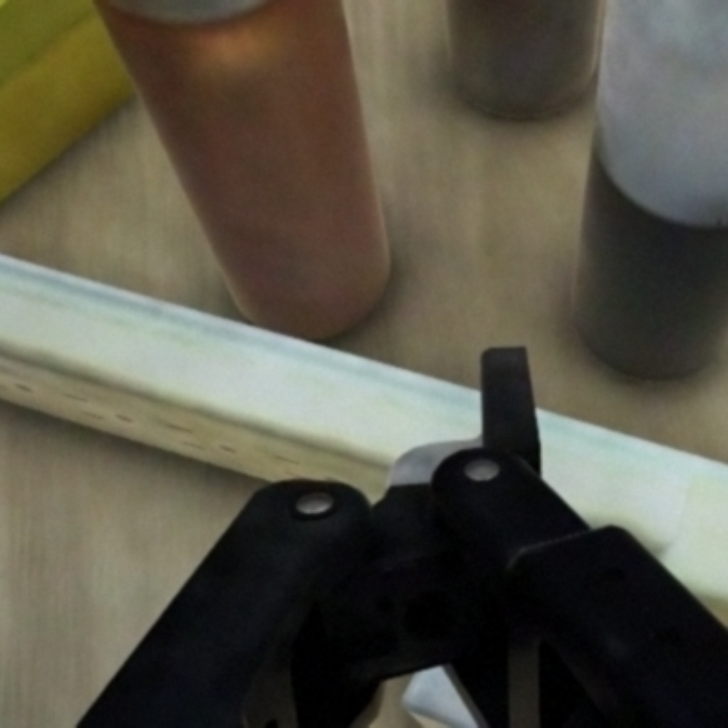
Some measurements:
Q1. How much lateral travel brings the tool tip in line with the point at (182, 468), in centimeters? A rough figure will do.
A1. 12 cm to the left

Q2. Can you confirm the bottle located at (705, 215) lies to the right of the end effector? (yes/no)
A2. Yes

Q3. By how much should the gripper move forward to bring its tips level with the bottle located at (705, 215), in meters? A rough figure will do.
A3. 0.07 m

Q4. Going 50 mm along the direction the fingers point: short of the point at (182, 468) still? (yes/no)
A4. Yes

